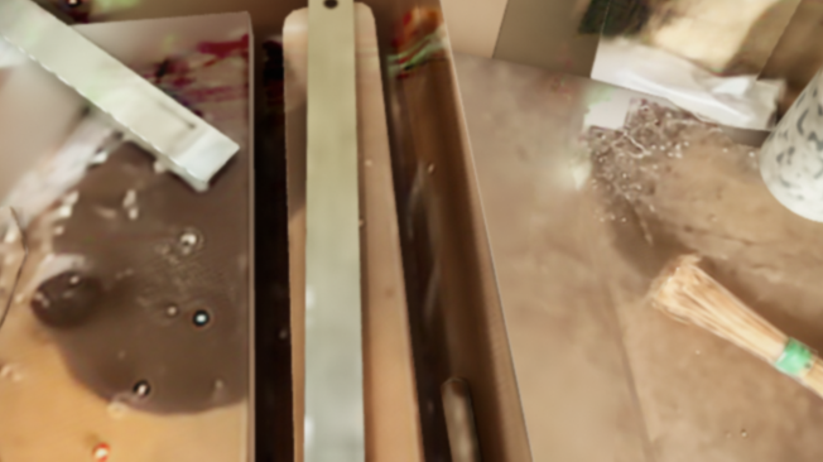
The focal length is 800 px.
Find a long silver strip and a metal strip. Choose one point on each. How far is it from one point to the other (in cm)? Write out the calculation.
Long silver strip: pixel (176, 123), depth ~ 32.2 cm
Metal strip: pixel (328, 206), depth ~ 30.5 cm
Gap in the image plane ~ 7.0 cm
Depth gap = 32.2 - 30.5 = 1.7 cm
Total distance = sqrt(gap in the image plane**2 + depth gap**2) = sqrt(7.0**2 + 1.7**2) = 7.2 cm
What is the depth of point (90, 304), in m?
0.292
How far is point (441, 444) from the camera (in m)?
0.286
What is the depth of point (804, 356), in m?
1.022
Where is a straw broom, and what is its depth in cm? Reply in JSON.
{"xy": [703, 301], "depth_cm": 106.8}
